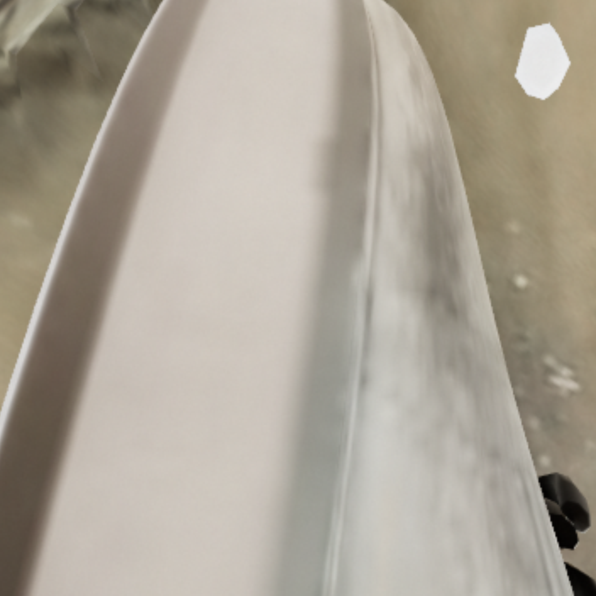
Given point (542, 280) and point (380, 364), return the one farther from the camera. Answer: Point (542, 280)
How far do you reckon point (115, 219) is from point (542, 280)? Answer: 120 mm
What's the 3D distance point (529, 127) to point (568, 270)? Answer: 39 mm
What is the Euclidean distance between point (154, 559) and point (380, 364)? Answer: 22 mm
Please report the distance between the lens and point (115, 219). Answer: 43 mm
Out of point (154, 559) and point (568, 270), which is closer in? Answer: Point (154, 559)
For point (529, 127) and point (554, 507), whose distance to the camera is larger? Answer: Point (529, 127)
